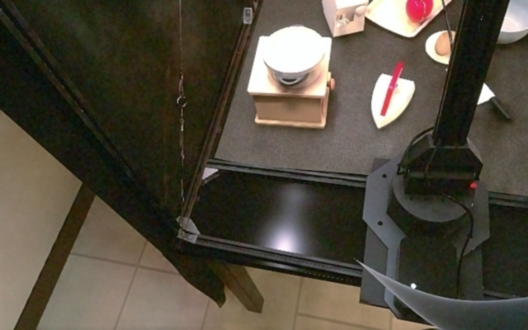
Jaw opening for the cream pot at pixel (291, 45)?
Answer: About 115 mm.
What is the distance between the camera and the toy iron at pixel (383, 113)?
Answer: About 816 mm.
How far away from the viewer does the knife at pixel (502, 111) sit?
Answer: About 804 mm.
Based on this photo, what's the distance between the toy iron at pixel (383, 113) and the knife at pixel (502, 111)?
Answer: About 233 mm.
